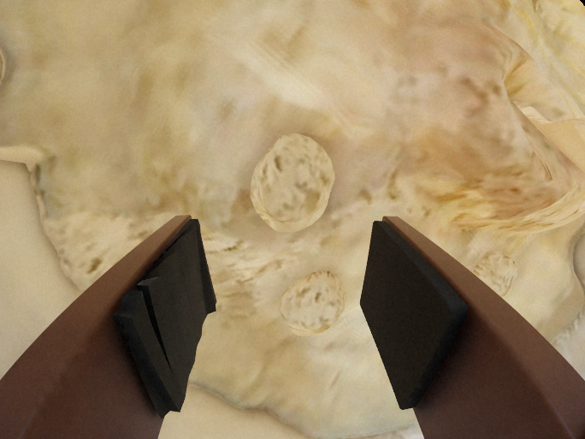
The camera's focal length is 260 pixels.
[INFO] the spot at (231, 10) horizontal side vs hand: Left
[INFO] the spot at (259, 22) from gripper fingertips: 87 millimetres
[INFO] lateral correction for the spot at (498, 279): Right
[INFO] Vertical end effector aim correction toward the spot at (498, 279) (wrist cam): Down
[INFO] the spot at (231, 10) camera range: 70 millimetres
